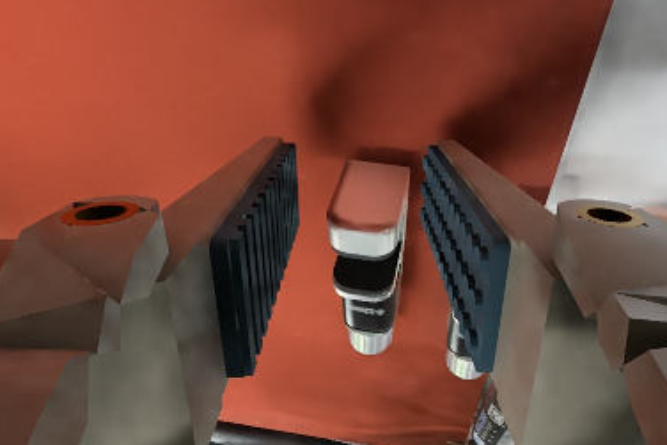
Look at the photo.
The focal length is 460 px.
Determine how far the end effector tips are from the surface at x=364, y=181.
0.3 inches

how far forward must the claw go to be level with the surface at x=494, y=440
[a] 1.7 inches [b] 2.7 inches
a

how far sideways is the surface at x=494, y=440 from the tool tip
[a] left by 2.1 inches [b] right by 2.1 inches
b

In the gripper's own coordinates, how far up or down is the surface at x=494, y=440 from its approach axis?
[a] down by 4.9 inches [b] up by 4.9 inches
a

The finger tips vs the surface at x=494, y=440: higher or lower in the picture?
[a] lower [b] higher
b

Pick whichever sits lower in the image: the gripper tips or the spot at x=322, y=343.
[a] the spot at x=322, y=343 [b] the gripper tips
a

